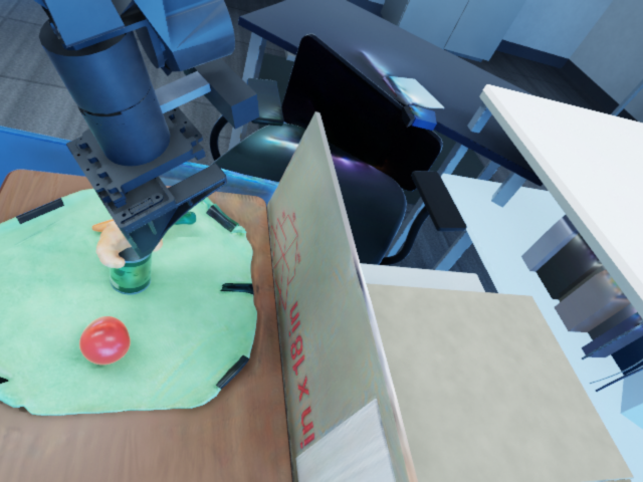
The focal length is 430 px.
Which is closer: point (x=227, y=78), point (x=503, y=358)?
point (x=227, y=78)
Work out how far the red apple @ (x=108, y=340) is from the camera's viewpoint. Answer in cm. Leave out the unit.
38.6
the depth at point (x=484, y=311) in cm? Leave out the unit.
60.0
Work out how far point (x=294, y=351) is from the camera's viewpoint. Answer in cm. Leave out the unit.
46.0
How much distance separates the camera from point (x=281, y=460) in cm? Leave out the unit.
40.9
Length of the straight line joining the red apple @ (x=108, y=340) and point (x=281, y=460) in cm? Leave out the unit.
20.0
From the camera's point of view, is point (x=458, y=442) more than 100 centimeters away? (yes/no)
No.
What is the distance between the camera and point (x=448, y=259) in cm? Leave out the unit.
150.2
